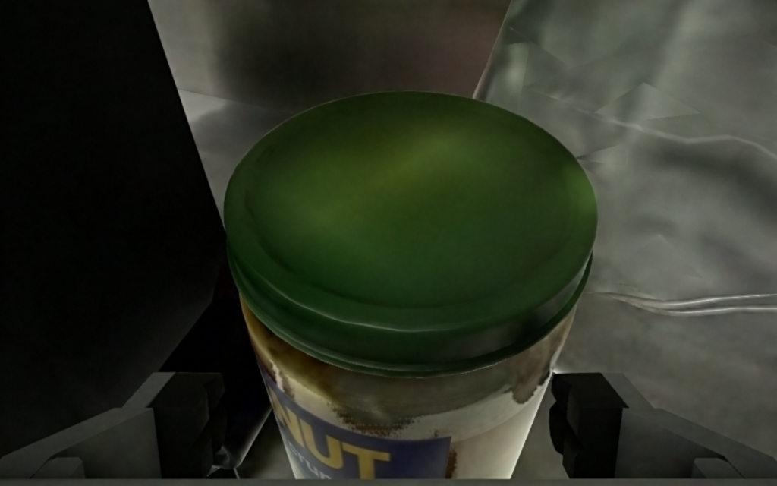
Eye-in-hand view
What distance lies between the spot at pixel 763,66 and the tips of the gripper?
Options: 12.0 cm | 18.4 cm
12.0 cm
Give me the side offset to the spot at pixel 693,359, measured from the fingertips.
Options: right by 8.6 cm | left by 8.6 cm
right by 8.6 cm
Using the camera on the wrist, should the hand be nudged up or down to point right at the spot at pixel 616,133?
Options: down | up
up
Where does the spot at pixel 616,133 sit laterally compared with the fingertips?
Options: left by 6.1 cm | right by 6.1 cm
right by 6.1 cm
